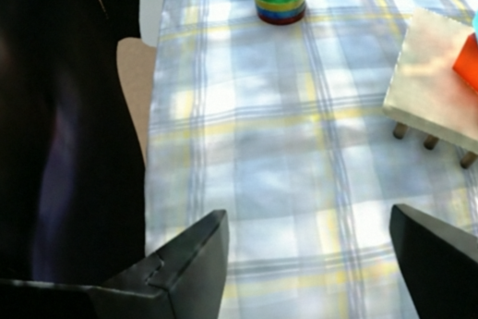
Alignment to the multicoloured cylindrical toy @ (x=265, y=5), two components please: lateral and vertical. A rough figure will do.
Left by 1 in and up by 3 in
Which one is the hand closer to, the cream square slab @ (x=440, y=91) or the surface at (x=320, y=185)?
The surface at (x=320, y=185)
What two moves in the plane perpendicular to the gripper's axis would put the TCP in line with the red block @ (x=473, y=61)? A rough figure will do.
Right by 4 in and up by 2 in
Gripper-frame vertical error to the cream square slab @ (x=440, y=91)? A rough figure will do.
Up by 1 in
